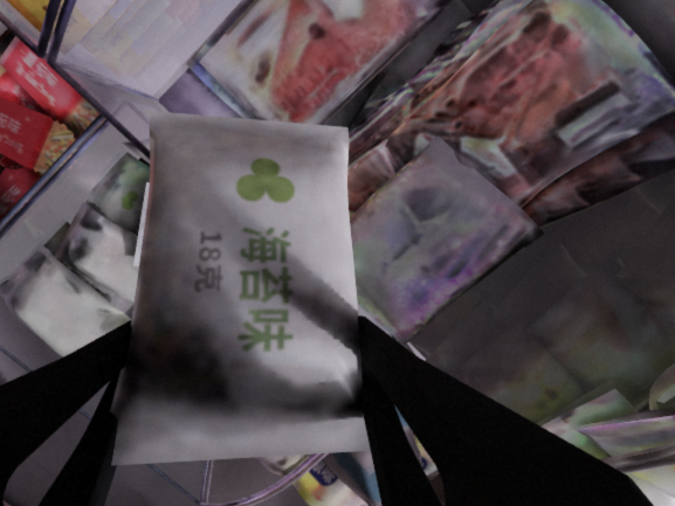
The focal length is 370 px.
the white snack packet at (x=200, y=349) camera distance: 0.099 meters
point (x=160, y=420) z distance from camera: 0.101 meters
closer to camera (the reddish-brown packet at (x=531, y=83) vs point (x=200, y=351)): point (x=200, y=351)
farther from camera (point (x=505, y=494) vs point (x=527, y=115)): point (x=527, y=115)
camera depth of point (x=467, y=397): 0.079 meters
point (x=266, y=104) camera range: 0.266 meters
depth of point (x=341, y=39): 0.254 meters
